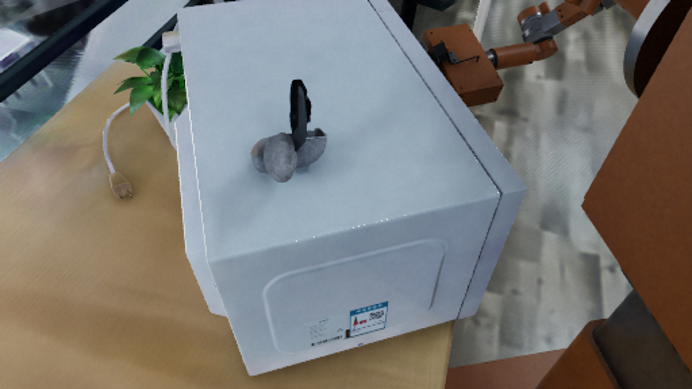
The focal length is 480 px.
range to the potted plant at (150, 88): 81cm
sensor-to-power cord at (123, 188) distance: 79cm
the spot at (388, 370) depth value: 61cm
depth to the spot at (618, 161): 40cm
